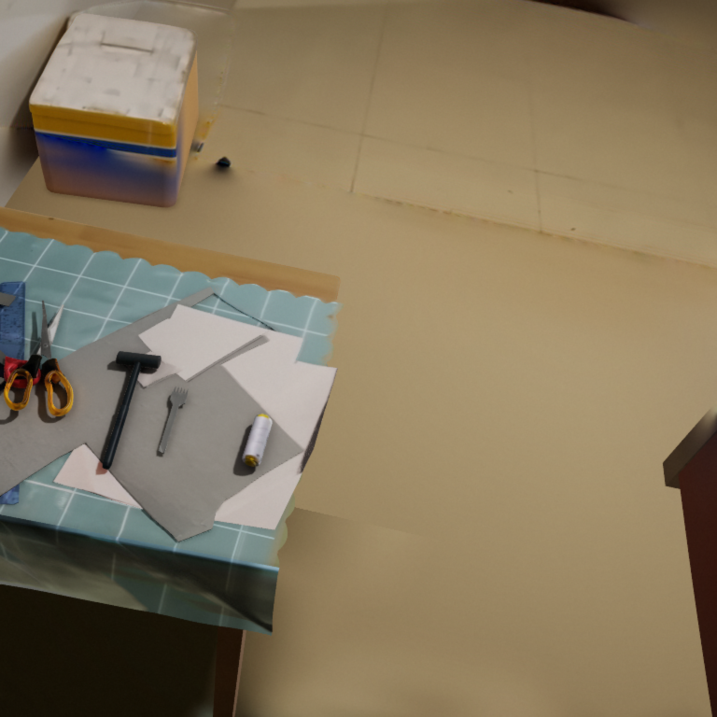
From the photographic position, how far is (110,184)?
230.0 cm

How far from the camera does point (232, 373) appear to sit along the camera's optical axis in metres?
0.953

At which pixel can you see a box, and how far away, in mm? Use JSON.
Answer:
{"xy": [126, 161], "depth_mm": 2241}

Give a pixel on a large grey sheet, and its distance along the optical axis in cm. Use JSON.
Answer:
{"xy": [204, 466], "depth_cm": 86.1}

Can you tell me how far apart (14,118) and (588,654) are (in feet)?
6.835

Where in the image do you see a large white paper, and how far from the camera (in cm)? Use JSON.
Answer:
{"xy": [305, 398], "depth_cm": 94.7}

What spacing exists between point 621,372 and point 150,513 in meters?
1.728

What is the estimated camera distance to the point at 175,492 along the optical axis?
835mm

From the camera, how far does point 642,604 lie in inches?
69.03

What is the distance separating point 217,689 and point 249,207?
156.5 cm

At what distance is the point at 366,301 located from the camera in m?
2.244

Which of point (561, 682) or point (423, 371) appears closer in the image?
point (561, 682)

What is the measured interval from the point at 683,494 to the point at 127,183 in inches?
70.06

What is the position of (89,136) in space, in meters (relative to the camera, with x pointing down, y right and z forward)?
(-0.634, -0.770, 2.179)

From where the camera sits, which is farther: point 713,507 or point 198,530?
point 713,507

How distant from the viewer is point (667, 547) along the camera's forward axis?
186.3cm

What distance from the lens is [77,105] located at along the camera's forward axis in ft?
6.979

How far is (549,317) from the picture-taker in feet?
7.626

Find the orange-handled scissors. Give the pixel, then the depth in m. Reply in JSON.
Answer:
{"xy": [49, 335], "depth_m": 0.930}

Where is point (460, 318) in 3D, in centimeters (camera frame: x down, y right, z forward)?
(-11.8, 30.3, 226.0)

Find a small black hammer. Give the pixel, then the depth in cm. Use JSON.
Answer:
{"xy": [122, 358], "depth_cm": 92.3}

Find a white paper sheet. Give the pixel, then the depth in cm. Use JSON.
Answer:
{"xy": [182, 348], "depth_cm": 96.3}
